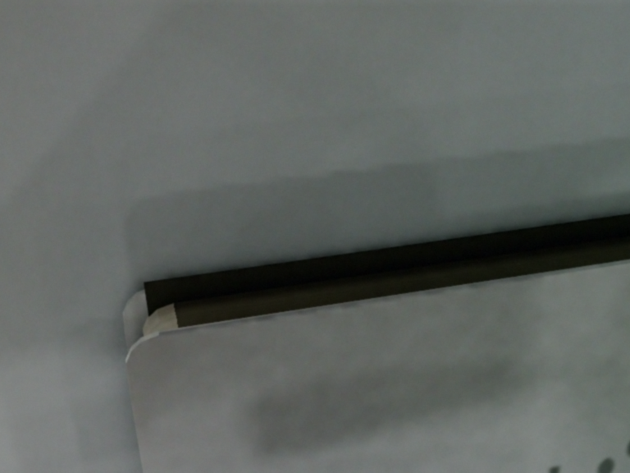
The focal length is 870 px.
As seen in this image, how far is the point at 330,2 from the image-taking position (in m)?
0.091

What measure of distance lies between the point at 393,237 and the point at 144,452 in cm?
3.8

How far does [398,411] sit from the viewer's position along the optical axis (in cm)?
10.6

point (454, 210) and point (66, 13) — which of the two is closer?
point (66, 13)

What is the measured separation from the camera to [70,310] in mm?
101

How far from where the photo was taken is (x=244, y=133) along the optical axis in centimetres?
9.6

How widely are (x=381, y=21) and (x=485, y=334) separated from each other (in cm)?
3.8

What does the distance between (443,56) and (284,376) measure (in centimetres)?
4.0

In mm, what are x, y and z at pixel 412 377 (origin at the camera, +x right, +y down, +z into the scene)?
(12, 17, 104)

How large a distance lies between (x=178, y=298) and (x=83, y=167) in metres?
0.019

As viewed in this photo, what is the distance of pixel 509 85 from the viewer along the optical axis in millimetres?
100

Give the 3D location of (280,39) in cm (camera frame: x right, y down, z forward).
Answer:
(-0.4, -2.1, 9.1)

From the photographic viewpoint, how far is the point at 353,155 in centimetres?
10.0

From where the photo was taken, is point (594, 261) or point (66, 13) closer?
point (66, 13)

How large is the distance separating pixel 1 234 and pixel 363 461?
0.051m

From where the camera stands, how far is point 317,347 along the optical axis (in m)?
0.098

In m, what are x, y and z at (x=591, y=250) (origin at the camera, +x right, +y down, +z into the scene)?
(0.035, 0.002, 0.109)

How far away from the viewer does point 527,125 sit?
10.3 centimetres

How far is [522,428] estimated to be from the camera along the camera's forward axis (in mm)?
112
